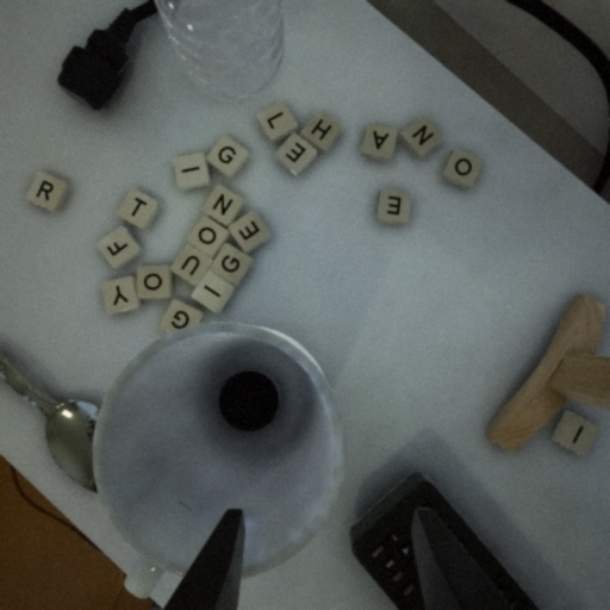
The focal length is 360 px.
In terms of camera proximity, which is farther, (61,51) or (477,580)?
(61,51)

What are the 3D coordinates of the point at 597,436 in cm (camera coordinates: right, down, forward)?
(17.2, 7.8, 21.5)

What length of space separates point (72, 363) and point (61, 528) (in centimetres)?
84.8

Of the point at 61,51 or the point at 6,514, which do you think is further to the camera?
the point at 6,514

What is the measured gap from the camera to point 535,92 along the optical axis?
274 millimetres

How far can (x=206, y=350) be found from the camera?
0.189 meters

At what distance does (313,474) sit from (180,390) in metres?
0.081

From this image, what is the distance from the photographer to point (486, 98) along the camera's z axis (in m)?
0.310

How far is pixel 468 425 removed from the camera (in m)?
0.215

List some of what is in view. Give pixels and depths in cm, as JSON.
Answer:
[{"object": "tile", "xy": [197, 167], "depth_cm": 22.0}, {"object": "black cable", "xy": [83, 72], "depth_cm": 20.7}]

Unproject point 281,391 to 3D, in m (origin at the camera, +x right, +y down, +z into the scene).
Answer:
(-0.013, 0.050, 0.210)

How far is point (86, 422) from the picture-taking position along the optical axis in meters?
0.213

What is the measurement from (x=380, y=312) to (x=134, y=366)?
143mm

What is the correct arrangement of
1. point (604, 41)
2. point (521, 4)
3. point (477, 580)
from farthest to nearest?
point (604, 41), point (521, 4), point (477, 580)

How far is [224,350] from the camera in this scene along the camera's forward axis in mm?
206

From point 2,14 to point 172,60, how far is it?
0.368 ft

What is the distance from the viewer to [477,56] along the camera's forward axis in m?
0.287

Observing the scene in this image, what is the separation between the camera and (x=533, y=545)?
21.1 cm
